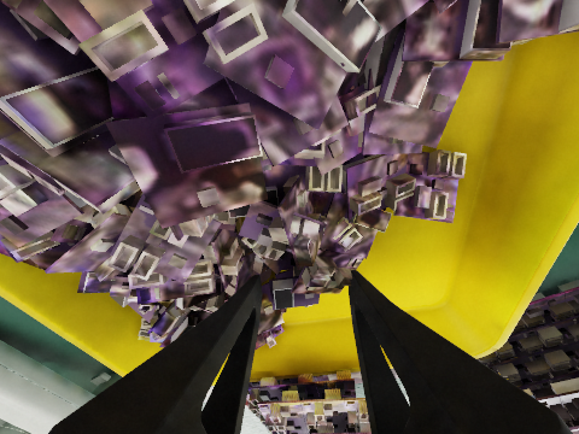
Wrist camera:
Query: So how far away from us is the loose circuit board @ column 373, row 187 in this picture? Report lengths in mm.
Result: about 86 mm
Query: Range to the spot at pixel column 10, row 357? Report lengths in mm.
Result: about 193 mm
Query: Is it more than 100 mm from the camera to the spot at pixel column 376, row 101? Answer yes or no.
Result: no
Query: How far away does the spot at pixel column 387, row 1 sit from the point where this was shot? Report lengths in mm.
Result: about 48 mm
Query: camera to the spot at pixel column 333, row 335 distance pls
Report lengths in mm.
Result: about 165 mm
